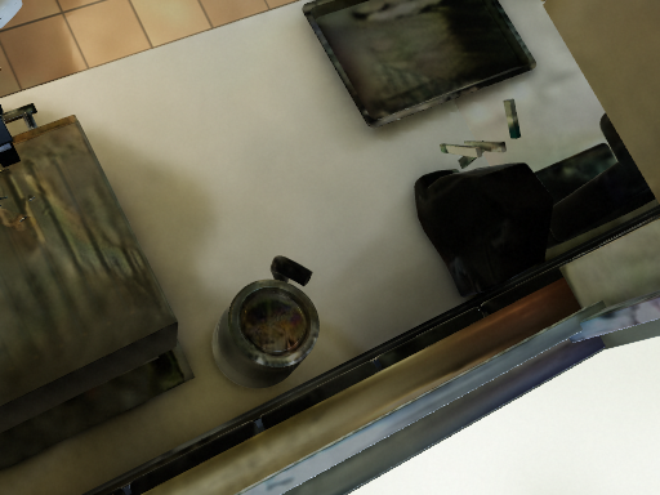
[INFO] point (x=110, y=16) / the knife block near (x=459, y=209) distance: 5 feet
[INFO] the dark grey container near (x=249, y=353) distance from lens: 3 feet
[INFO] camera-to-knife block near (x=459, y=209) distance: 4 feet
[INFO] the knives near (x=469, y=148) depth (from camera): 4 feet
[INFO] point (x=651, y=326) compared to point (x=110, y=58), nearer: point (x=651, y=326)
